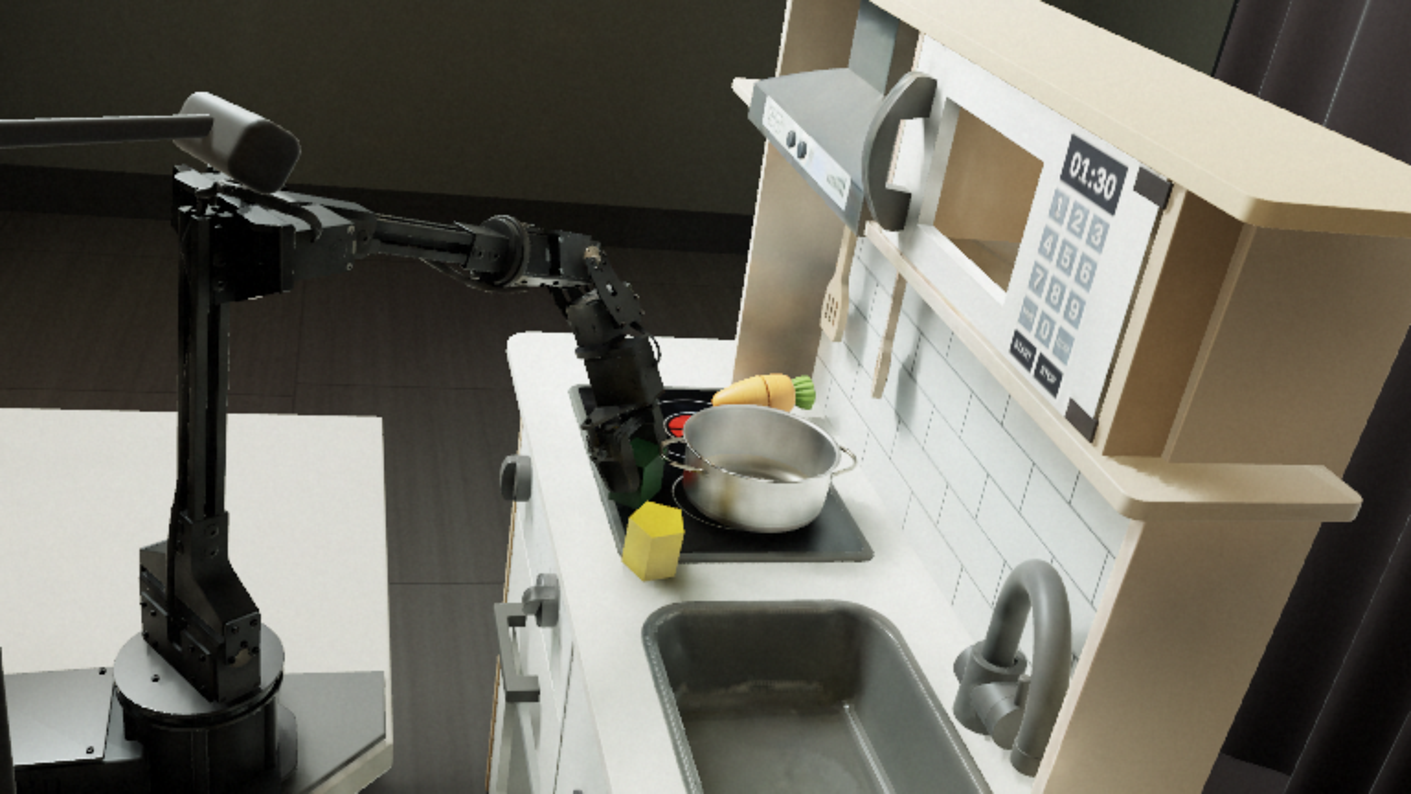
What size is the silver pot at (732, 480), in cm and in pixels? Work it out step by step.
Physical size ≈ 12.4 cm
Opposite edges: (693, 415), (817, 514)
Size in pixels = √((817 - 693)² + (514 - 415)²) = 159 px
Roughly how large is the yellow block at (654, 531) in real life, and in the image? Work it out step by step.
Physical size ≈ 5.2 cm
Opposite edges: (645, 580), (660, 505)
Size in pixels = √((660 - 645)² + (580 - 505)²) = 76 px
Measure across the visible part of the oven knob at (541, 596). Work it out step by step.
Physical size ≈ 4.0 cm
Opposite edges: (541, 573), (541, 628)
Size in pixels = 628 - 573 = 55 px
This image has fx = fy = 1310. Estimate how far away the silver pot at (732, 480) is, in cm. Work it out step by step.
Depth = focal length · physical size / size in pixels = 1310 · 12.4 / 159 = 102.2 cm
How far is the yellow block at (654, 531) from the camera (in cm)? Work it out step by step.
Depth = focal length · physical size / size in pixels = 1310 · 5.2 / 76 = 89.6 cm
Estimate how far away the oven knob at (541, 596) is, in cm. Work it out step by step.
Depth = focal length · physical size / size in pixels = 1310 · 4.0 / 55 = 95.3 cm
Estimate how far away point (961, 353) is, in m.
0.93
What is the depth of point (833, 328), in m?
1.11
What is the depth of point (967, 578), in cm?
91.5
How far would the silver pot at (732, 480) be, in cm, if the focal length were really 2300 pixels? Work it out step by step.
Depth = focal length · physical size / size in pixels = 2300 · 12.4 / 159 = 179.4 cm
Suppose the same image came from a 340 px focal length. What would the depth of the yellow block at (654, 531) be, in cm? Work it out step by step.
Depth = focal length · physical size / size in pixels = 340 · 5.2 / 76 = 23.3 cm
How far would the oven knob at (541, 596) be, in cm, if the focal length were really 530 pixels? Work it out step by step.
Depth = focal length · physical size / size in pixels = 530 · 4.0 / 55 = 38.5 cm
